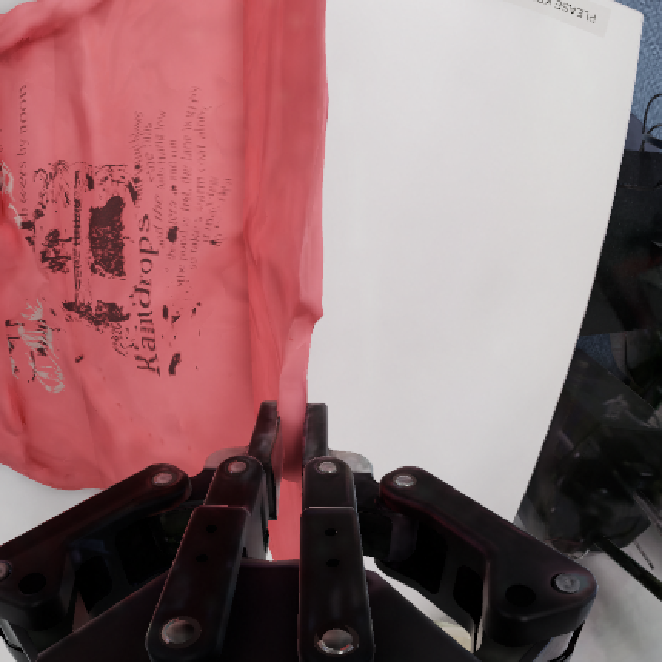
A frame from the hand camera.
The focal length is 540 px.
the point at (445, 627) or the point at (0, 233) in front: the point at (0, 233)
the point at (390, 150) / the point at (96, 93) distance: 18 centimeters
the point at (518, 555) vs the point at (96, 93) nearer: the point at (518, 555)
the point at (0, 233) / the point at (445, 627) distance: 47 centimeters
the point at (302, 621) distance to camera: 8 centimeters
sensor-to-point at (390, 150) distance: 33 centimeters
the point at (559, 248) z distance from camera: 35 centimeters
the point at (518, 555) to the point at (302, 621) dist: 5 centimeters
